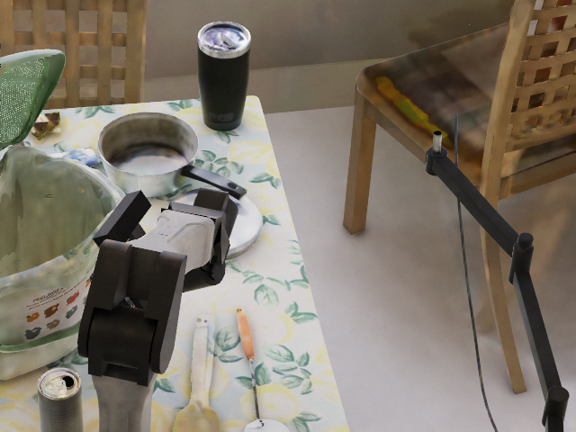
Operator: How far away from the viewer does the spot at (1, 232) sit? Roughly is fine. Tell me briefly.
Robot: About 2.4 m.
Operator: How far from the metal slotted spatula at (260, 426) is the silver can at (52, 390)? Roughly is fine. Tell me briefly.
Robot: Somewhere around 0.3 m.
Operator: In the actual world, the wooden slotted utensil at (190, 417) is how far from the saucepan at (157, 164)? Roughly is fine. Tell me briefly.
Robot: 0.6 m or so.
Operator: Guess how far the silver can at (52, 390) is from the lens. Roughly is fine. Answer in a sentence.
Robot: I'd say 2.1 m.
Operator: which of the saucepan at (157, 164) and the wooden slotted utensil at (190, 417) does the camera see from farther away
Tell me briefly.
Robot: The saucepan, I'd say.
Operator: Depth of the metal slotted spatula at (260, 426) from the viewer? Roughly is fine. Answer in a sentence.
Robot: That's 2.3 m.
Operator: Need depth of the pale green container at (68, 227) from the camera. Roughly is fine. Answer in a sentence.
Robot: It's roughly 2.4 m from the lens.
